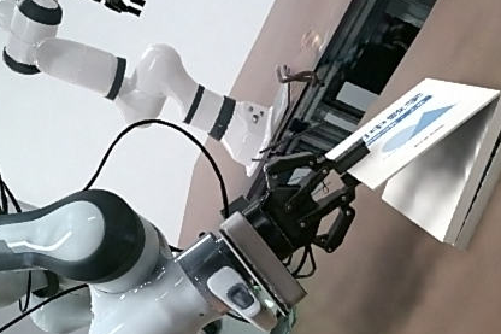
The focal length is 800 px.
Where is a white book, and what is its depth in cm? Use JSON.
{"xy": [412, 156], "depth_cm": 84.9}
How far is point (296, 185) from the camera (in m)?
0.937
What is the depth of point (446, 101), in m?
0.938
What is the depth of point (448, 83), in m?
0.994
